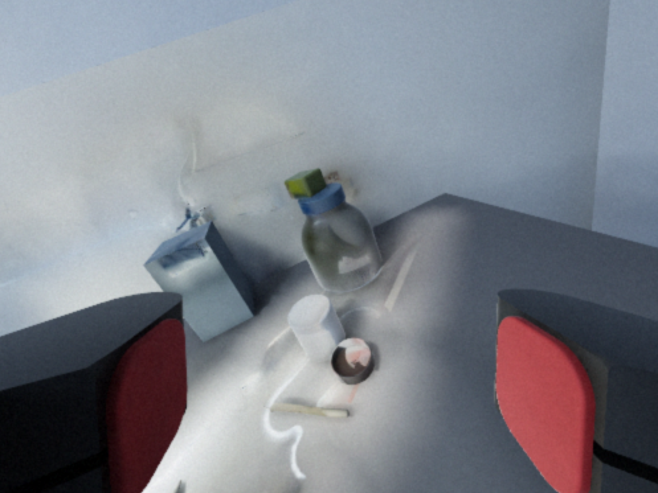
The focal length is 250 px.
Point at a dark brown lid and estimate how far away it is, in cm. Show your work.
Location: (352, 366)
Opposite edges: (352, 338), (352, 384)
Apparent span = 384 - 338 = 46 px
True span ≈ 6.2 cm
Distance = focal length · true span / apparent span = 250 · 6.2 / 46 = 33.7 cm
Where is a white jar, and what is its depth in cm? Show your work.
Location: (315, 325)
Opposite edges: (303, 298), (330, 354)
Apparent span = √((330 - 303)² + (354 - 298)²) = 62 px
True span ≈ 8.9 cm
Distance = focal length · true span / apparent span = 250 · 8.9 / 62 = 35.9 cm
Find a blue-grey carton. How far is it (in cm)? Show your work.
Location: (219, 276)
Opposite edges: (173, 236), (229, 329)
Apparent span = √((229 - 173)² + (329 - 236)²) = 109 px
True span ≈ 21.9 cm
Distance = focal length · true span / apparent span = 250 · 21.9 / 109 = 50.2 cm
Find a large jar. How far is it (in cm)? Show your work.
Location: (331, 227)
Opposite edges: (316, 194), (359, 286)
Apparent span = √((359 - 316)² + (286 - 194)²) = 102 px
True span ≈ 19.3 cm
Distance = focal length · true span / apparent span = 250 · 19.3 / 102 = 47.3 cm
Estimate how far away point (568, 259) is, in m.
0.378
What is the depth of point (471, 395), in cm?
27.0
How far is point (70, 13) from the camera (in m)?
0.411
